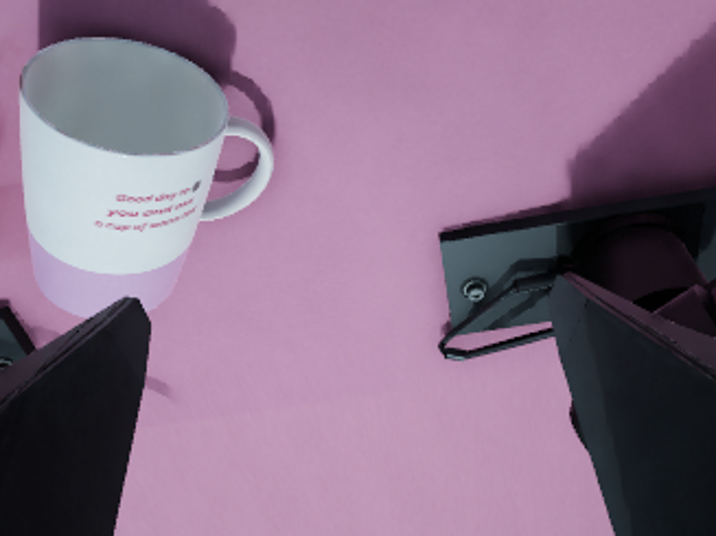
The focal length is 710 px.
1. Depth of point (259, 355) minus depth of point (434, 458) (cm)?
-7.4 centimetres
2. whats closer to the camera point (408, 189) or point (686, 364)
Point (686, 364)
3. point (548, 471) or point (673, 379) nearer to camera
Point (673, 379)
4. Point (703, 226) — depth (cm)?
38.7 centimetres
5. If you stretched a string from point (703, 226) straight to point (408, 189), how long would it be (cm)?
16.6 centimetres
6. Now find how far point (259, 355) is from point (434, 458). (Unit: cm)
16.4 centimetres
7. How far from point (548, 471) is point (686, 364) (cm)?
47.9 centimetres
